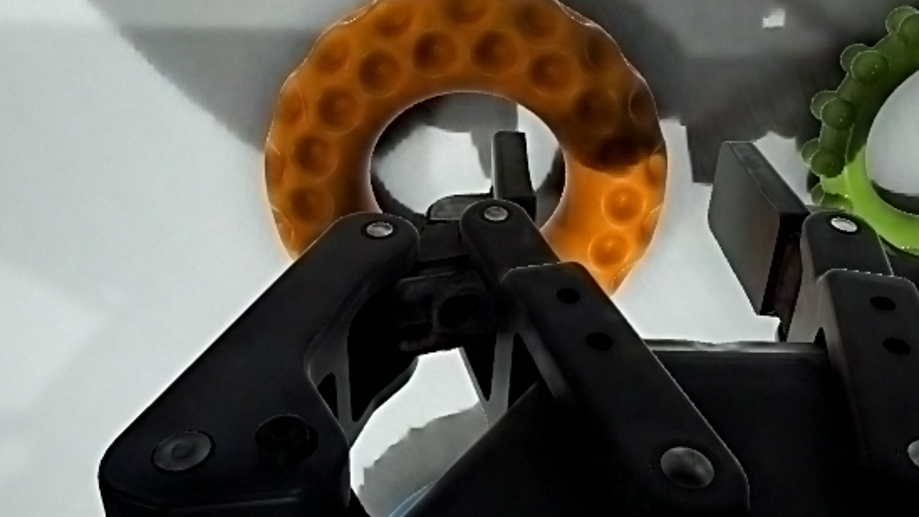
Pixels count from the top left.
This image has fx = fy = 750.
Question: How far apart are the jaw tips and the spot at <64, 64>?
Answer: ~0.126 m

Question: How far apart are the jaw tips and the spot at <84, 187>?
Answer: ~0.127 m

